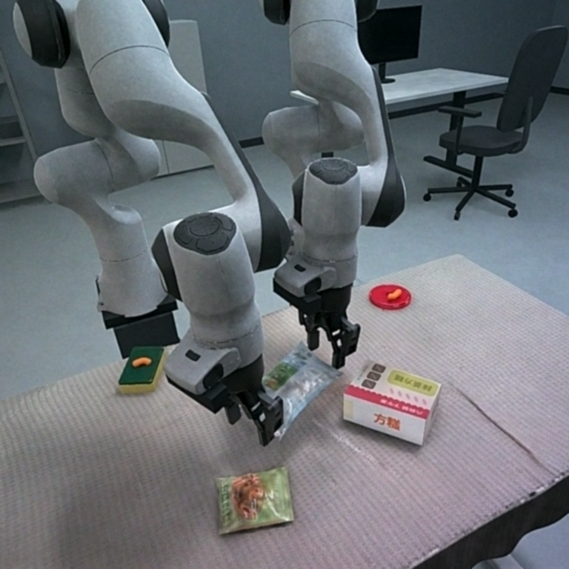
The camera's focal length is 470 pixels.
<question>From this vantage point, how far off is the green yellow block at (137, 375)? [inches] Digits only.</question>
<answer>36.2</answer>
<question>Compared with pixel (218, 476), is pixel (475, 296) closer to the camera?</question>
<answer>No</answer>
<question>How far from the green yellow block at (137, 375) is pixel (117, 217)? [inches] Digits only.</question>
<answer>13.1</answer>
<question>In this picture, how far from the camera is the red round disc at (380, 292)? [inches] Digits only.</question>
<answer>45.1</answer>
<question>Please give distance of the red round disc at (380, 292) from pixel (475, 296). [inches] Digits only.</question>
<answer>8.7</answer>
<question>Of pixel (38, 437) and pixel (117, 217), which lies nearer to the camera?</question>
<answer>pixel (38, 437)</answer>
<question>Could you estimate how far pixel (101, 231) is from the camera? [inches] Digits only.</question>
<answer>39.6</answer>
